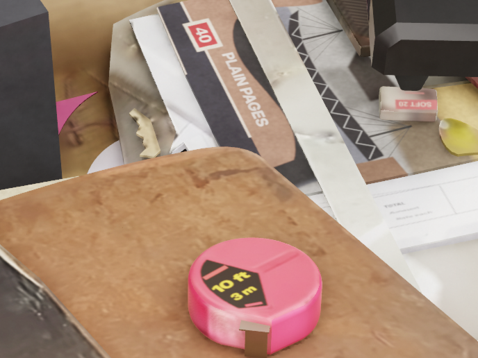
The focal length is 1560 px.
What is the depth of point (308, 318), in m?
0.64
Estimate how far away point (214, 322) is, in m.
0.63
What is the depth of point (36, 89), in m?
0.81
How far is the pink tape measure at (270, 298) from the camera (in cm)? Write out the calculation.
True size ≈ 5.5 cm
Endpoints: (188, 298), (321, 298)
Size in the image = 321 − 188 = 133 px
Distance = focal length × true size ÷ size in the image = 1560 × 5.5 ÷ 133 = 64.5 cm
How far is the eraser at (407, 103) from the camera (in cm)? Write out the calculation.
True size ≈ 3.2 cm
Endpoints: (378, 102), (437, 105)
Size in the image = √((437 − 378)² + (105 − 102)²) = 59 px
Distance = focal length × true size ÷ size in the image = 1560 × 3.2 ÷ 59 = 84.6 cm
